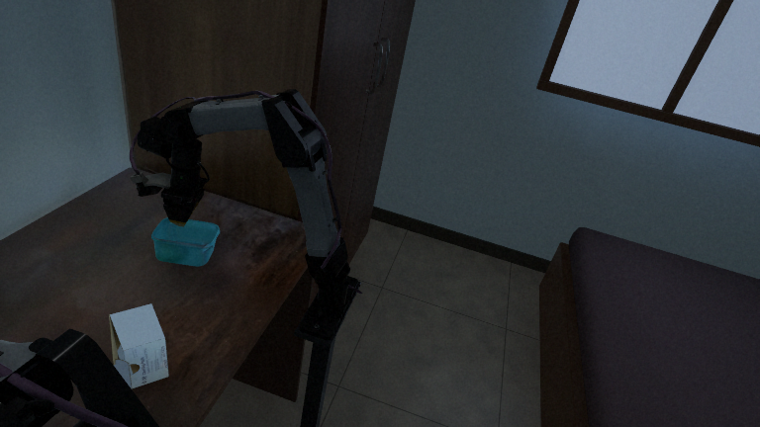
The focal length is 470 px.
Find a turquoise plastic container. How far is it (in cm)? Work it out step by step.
Location: (194, 250)
Endpoints: (151, 237), (214, 246)
Apparent size = √((214 - 151)² + (246 - 237)²) = 64 px
Actual size ≈ 13.4 cm
Distance = focal length · actual size / apparent size = 470 · 13.4 / 64 = 98.4 cm
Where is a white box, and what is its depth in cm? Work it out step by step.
Location: (147, 337)
Endpoints: (128, 309), (147, 383)
Apparent size = √((147 - 128)² + (383 - 309)²) = 76 px
Actual size ≈ 13.1 cm
Distance = focal length · actual size / apparent size = 470 · 13.1 / 76 = 81.0 cm
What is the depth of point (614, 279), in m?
1.885
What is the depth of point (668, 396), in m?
1.417
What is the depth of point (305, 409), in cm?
123.2
